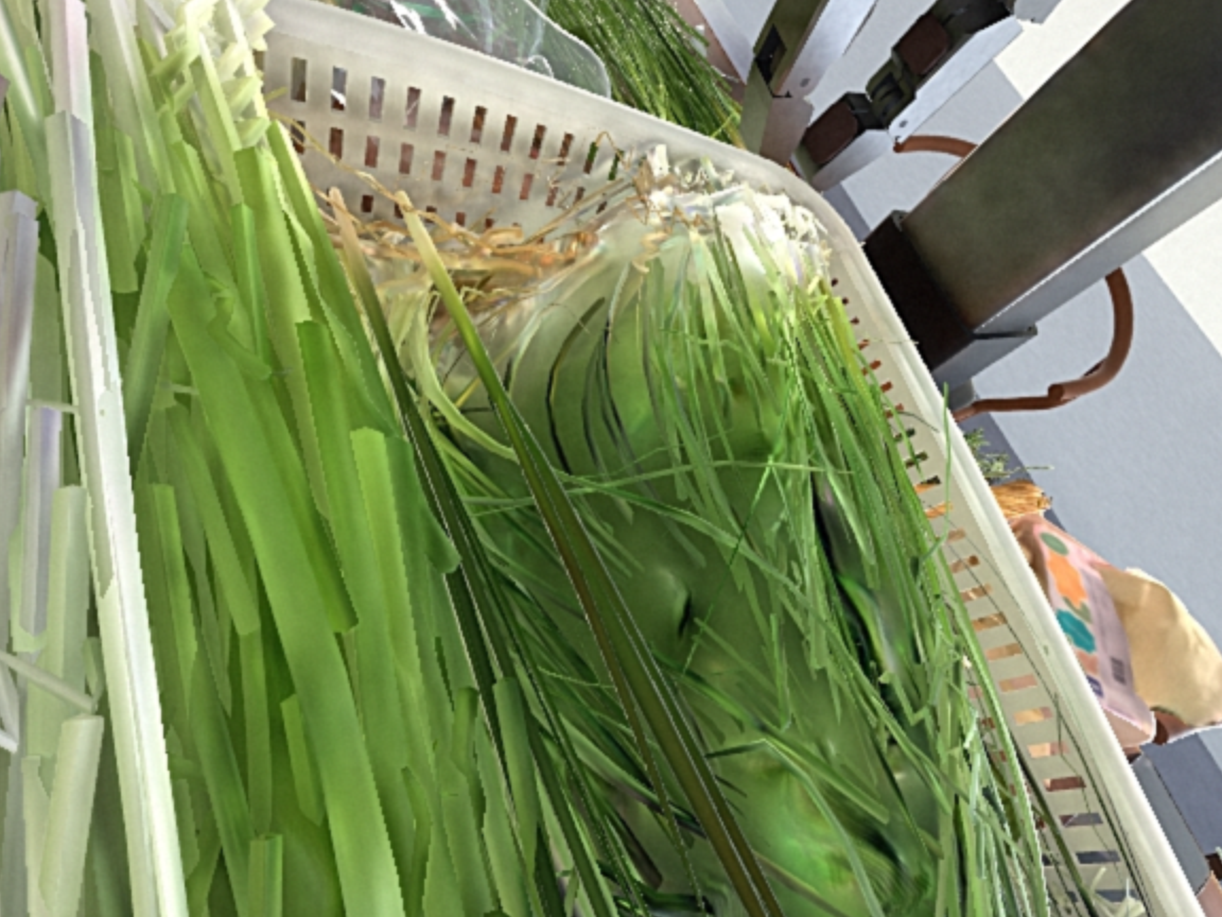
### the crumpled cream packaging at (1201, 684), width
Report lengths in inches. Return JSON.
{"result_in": 1.8}

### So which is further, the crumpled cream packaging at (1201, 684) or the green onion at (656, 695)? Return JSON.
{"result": "crumpled cream packaging"}

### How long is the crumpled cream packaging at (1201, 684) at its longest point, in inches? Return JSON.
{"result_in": 4.2}

